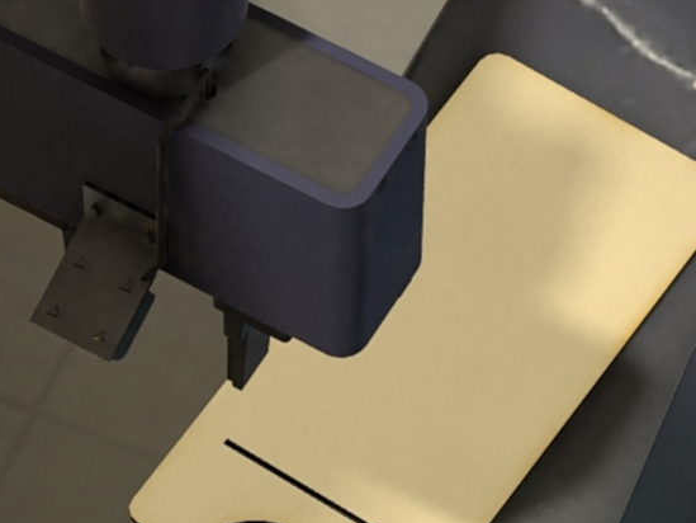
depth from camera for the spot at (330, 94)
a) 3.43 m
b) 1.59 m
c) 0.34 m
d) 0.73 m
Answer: b
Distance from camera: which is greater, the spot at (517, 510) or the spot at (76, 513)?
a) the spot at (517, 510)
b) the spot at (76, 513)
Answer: b
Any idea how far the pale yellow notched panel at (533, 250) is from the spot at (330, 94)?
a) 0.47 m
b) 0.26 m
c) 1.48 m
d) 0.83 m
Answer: b
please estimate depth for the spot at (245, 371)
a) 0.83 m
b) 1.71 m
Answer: b
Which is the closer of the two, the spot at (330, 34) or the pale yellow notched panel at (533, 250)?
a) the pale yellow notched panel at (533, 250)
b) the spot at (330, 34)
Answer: a
